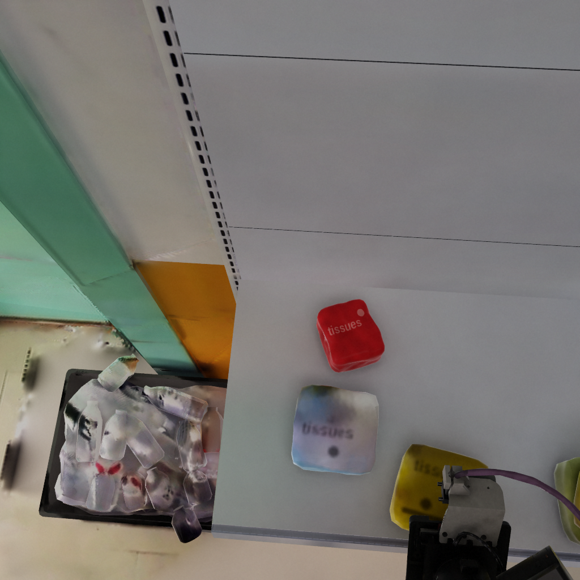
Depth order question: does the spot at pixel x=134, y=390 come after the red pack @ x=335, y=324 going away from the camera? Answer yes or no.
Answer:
Yes
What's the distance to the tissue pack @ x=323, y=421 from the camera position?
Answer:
82.4 centimeters
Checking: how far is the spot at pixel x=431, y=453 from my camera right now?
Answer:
81.0 centimeters
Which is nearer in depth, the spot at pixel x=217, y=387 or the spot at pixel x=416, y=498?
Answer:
The spot at pixel x=416, y=498
